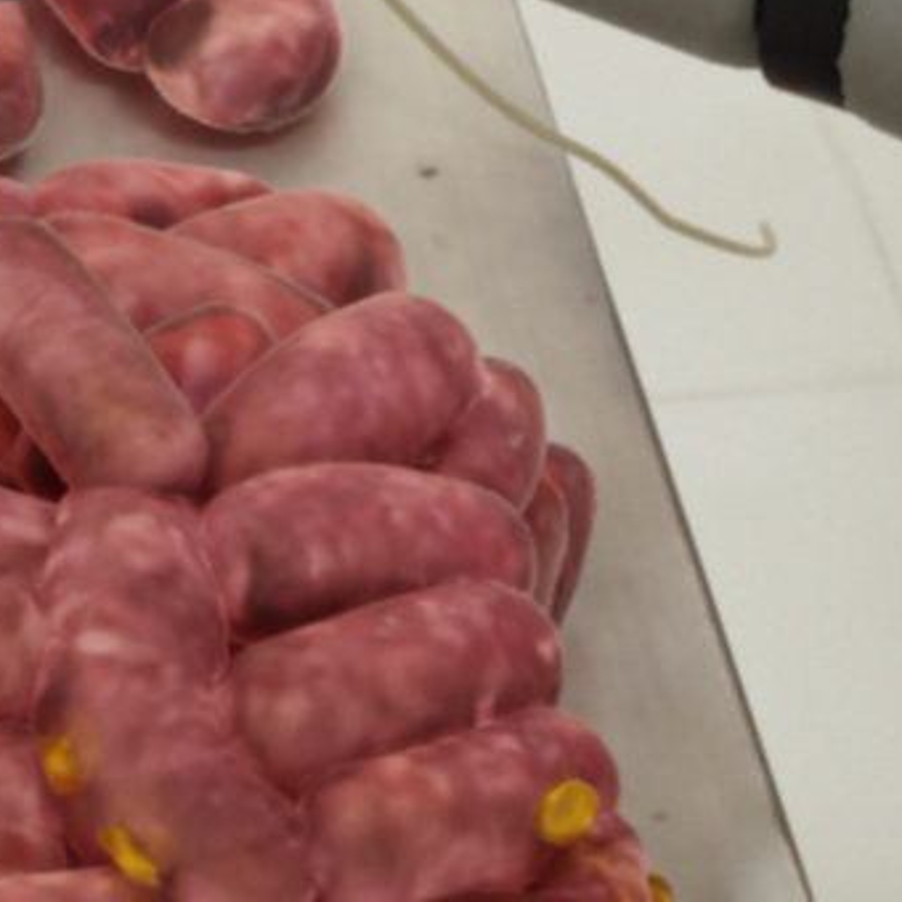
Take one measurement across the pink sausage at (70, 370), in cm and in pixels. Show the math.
Actual span ≈ 3.9 cm
Edges: (14, 413), (132, 324)
Apparent span = √((132 − 14)² + (413 − 324)²) = 148 px
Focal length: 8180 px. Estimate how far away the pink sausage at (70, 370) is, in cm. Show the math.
Depth = focal length × actual span / apparent span = 8180 × 3.9 / 148 = 215.6 cm
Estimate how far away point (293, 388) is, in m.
2.09
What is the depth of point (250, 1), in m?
2.33
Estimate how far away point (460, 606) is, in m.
2.04
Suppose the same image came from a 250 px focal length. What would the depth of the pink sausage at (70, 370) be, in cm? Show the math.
Depth = focal length × actual span / apparent span = 250 × 3.9 / 148 = 6.6 cm
